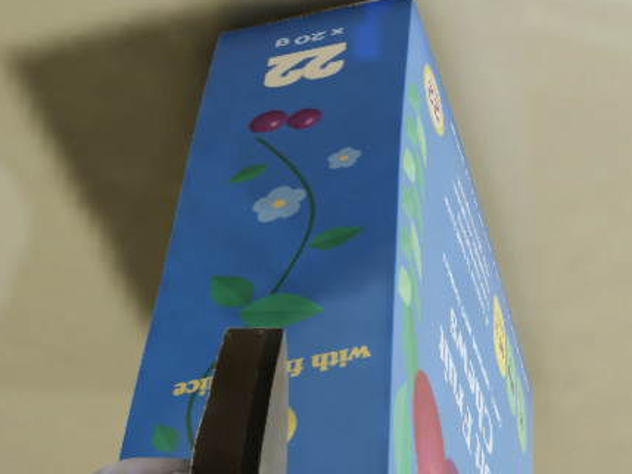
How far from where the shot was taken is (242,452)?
12.8cm

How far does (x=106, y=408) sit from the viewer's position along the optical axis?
0.49 m

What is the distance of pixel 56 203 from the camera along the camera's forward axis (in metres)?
0.42

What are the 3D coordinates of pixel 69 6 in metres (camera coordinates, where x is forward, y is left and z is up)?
(0.369, 0.069, 0.065)

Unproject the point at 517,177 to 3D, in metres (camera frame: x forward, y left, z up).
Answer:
(0.391, -0.062, 0.018)

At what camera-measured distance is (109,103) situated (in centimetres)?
39.1

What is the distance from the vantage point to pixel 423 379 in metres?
0.28

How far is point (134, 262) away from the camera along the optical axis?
0.43m

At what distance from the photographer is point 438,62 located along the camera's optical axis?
14.41 inches

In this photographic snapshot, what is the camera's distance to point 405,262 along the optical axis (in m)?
0.28

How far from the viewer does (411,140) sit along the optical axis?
1.028 ft
